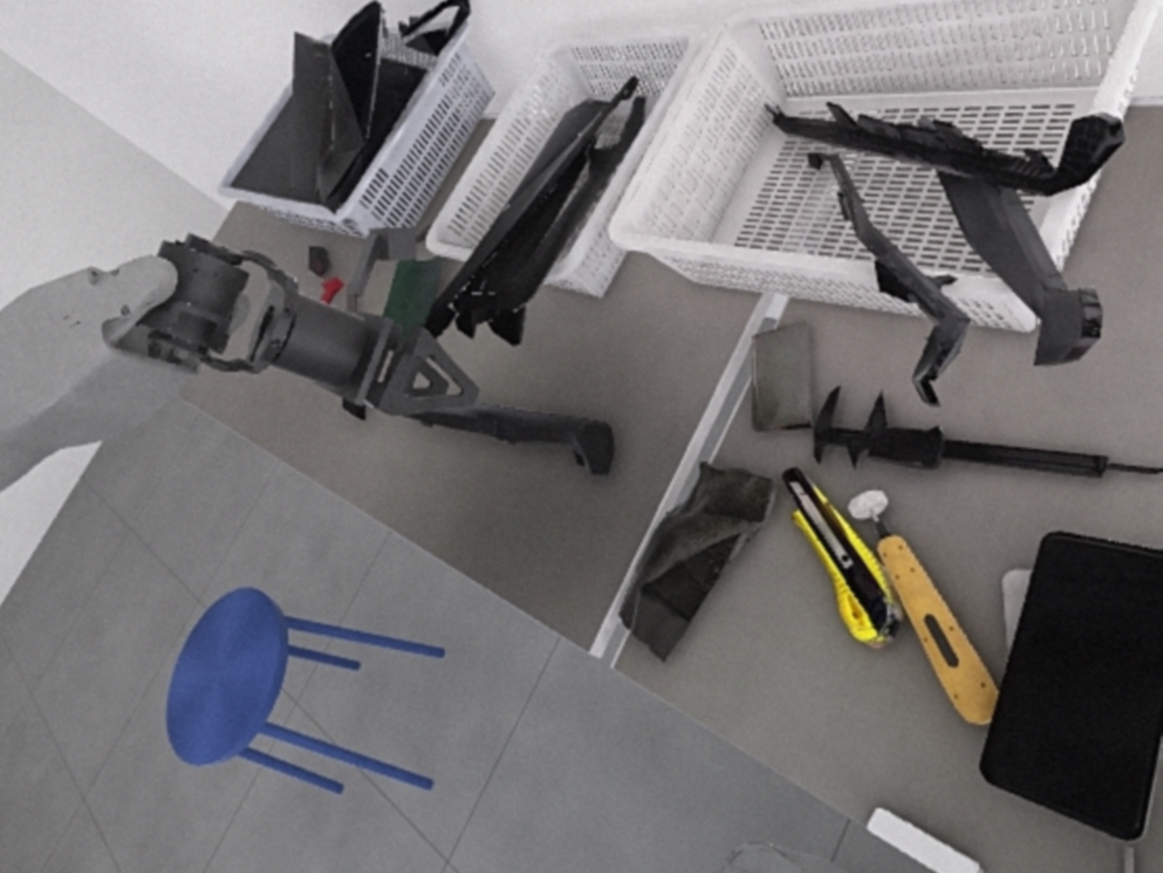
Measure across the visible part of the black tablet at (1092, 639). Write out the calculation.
True size ≈ 16.4 cm
Opposite edges: (1059, 814), (1111, 541)
Apparent size = √((1111 − 1059)² + (814 − 541)²) = 278 px
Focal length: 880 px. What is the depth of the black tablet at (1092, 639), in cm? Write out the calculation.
Distance = focal length × true size ÷ apparent size = 880 × 16.4 ÷ 278 = 51.9 cm
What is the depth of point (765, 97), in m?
0.940
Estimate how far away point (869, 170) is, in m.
0.839
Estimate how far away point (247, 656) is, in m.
1.550
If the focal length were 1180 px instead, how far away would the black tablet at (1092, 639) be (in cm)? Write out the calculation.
Distance = focal length × true size ÷ apparent size = 1180 × 16.4 ÷ 278 = 69.6 cm
